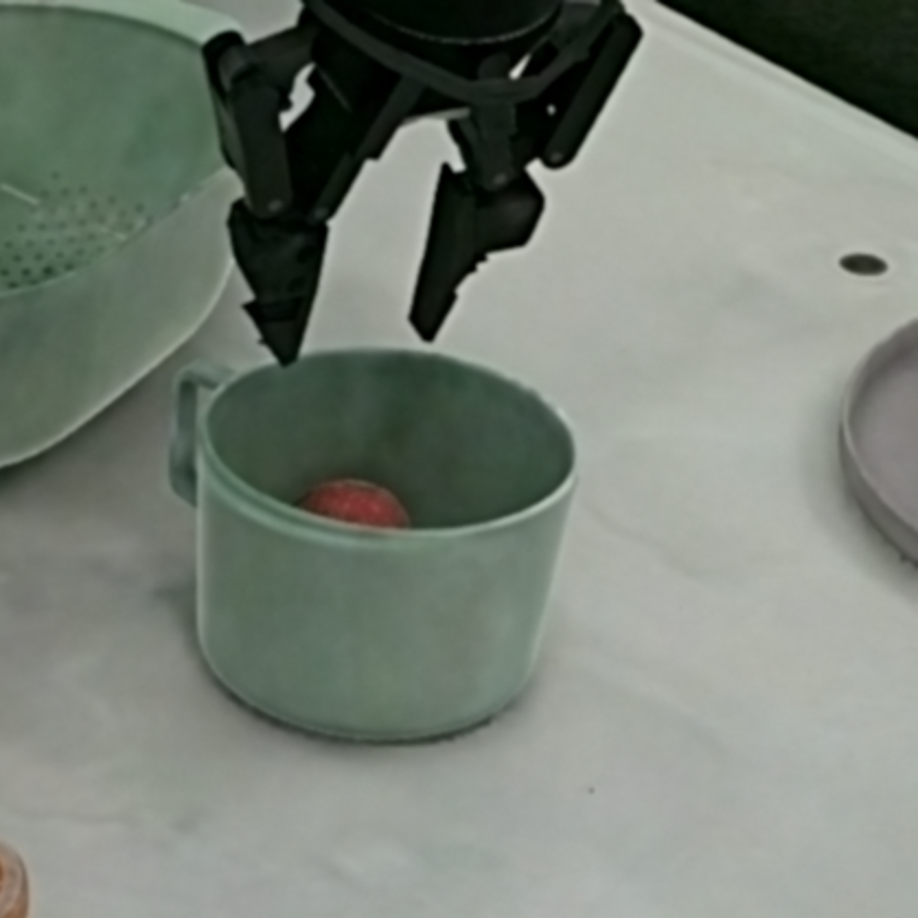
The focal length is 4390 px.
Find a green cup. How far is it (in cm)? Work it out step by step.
Location: (430, 632)
Edges: (197, 542), (562, 542)
Span in pixels = 562 - 197 = 365 px
Physical span: about 11.9 cm
Distance = focal length * physical span / span in pixels = 4390 * 11.9 / 365 = 143.1 cm
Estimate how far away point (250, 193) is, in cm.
133.1
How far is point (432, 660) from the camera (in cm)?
141.4
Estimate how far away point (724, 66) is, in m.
1.90
